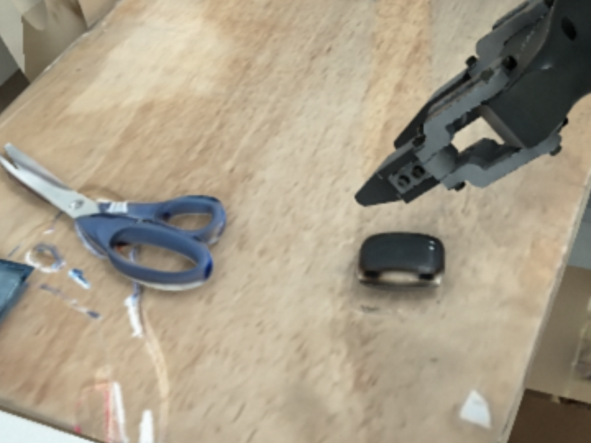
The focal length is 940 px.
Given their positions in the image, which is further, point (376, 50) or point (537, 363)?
point (537, 363)

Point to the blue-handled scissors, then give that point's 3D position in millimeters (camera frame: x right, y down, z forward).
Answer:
(112, 232), at (-120, 7, 614)

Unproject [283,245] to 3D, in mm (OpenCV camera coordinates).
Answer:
(-8, 15, 604)

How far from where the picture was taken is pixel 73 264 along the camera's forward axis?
0.61 metres

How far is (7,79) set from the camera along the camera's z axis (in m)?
1.00

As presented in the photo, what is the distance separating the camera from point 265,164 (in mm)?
667

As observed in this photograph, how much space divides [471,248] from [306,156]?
0.15 metres

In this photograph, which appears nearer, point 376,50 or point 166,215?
point 166,215

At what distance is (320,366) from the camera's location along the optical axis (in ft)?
1.74

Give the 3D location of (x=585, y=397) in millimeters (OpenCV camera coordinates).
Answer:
(277, 169, 916)

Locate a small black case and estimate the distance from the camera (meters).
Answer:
[384,268], 0.551 meters

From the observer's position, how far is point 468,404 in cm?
49.9

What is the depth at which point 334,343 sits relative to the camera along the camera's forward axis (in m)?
0.54

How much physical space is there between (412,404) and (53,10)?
541 mm

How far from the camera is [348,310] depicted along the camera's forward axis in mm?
557

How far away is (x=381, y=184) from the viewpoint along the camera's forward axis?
17.06 inches

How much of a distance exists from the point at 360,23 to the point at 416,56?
0.07 m

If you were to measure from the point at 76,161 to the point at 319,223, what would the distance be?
0.20 m
